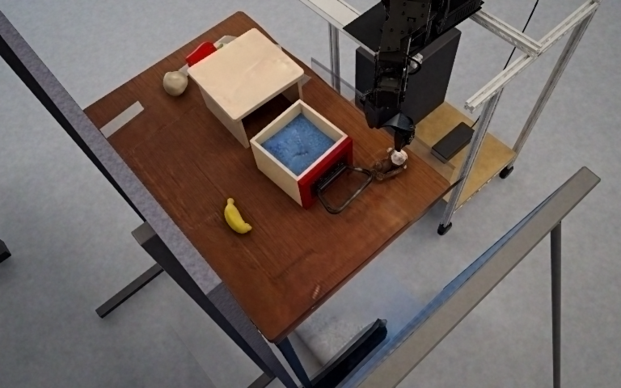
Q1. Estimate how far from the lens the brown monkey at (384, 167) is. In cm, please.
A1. 82.9 cm

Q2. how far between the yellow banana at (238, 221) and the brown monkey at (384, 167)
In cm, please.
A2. 26.1 cm

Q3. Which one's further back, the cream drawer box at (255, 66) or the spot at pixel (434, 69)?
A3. the spot at pixel (434, 69)

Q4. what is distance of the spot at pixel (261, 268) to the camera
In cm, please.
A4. 77.7 cm

